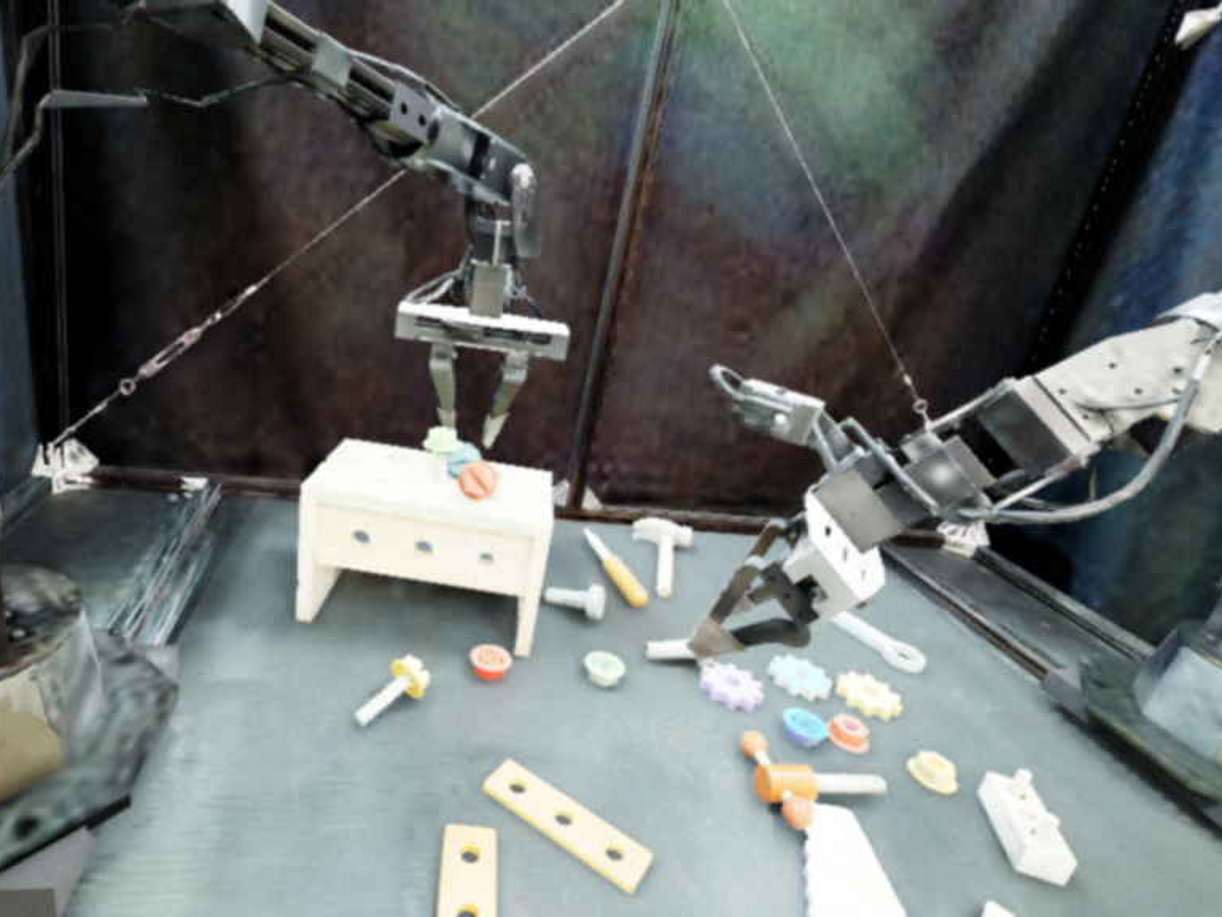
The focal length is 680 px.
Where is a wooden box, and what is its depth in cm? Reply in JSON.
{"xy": [374, 492], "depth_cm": 55.1}
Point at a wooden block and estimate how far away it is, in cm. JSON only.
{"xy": [1042, 857], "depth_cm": 44.3}
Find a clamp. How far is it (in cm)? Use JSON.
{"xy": [778, 784], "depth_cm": 46.4}
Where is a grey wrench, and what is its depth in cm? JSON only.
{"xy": [867, 636], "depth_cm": 69.7}
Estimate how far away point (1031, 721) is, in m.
0.615
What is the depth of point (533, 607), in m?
0.569
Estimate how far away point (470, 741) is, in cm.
48.4
